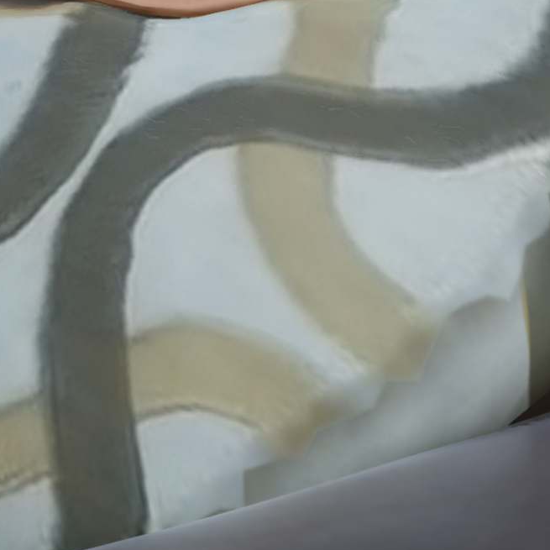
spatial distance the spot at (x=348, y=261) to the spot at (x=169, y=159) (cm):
5
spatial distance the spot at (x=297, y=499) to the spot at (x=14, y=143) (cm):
14
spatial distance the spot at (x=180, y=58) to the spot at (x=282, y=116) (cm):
3
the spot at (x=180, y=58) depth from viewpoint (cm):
53
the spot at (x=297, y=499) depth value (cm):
42
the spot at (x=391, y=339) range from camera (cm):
48
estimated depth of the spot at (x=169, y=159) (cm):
51
